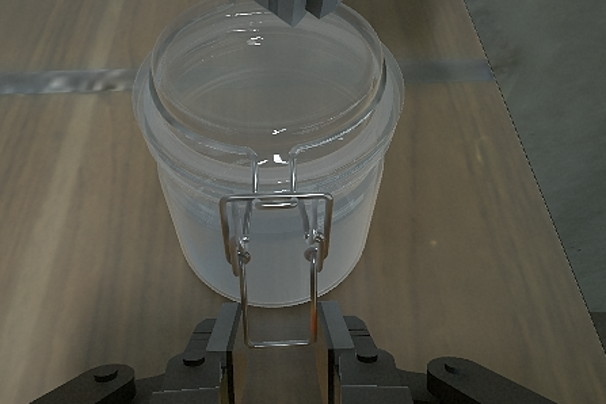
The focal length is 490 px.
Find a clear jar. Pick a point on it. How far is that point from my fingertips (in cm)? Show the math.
Where the fingertips would meet: pixel (280, 340), depth ~ 14.9 cm
Clear jar: pixel (213, 88), depth ~ 13.1 cm
Ahead = object depth - fingertip depth = 13.1 - 14.9 = -1.8 cm
Right of the fingertips ~ -1.8 cm
Down from the fingertips ~ -7.2 cm
Straight-line distance = sqrt(ahead**2 + right**2 + down**2) = sqrt((-1.8)**2 + (-1.8)**2 + (-7.2)**2) = 7.6 cm
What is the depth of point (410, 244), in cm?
20.8
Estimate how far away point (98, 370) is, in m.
0.105
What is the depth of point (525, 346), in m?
0.182
